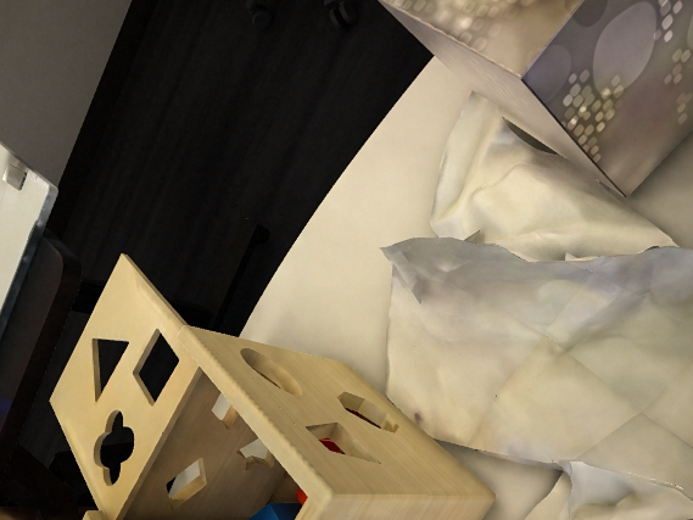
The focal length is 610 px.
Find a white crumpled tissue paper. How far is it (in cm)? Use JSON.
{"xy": [677, 421], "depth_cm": 27.1}
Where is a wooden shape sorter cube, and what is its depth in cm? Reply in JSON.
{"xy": [372, 491], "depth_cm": 25.9}
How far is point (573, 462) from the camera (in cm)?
28.2
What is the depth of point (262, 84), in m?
1.889
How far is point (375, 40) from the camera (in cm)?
158.0
